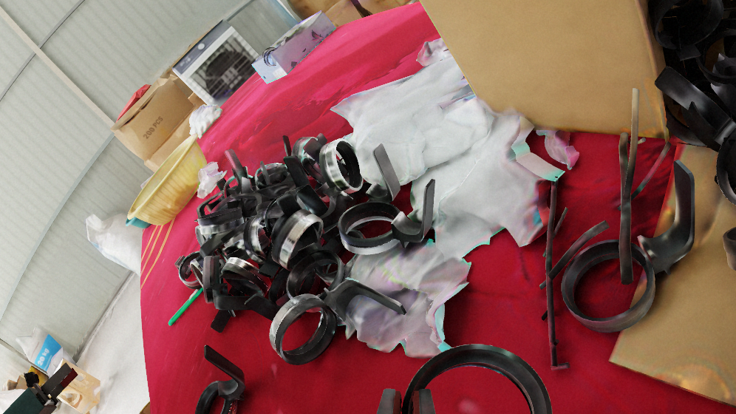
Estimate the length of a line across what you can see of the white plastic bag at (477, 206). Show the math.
Real size ≈ 13.5 cm
Endpoints: (435, 239), (541, 158)
Apparent size = sqrt((541 - 435)^2 + (239 - 158)^2) = 133 px
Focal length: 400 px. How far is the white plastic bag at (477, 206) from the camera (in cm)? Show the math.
Distance from the camera = focal length * real size / apparent size = 400 * 13.5 / 133 = 40.6 cm
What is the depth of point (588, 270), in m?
0.30
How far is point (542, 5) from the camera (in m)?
0.28
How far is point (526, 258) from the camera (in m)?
0.34
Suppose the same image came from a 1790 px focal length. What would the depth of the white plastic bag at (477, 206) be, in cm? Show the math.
Distance from the camera = focal length * real size / apparent size = 1790 * 13.5 / 133 = 181.7 cm
